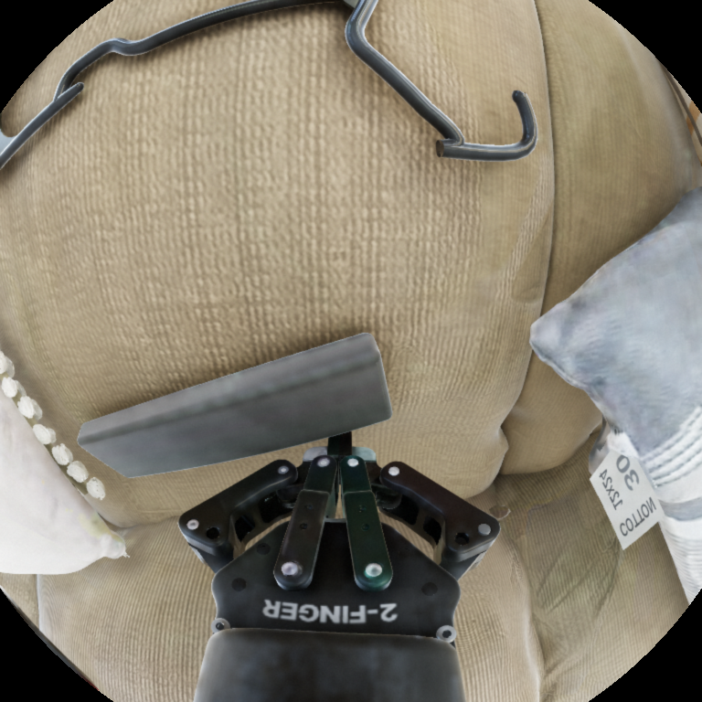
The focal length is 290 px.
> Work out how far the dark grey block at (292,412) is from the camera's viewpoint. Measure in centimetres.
About 12.4 cm.
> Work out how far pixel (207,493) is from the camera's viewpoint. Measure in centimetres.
About 18.7 cm.
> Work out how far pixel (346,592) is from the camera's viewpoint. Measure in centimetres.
About 6.9 cm.
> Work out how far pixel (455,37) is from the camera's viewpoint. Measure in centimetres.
About 7.3 cm.
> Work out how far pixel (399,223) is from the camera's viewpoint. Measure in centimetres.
About 11.3 cm.
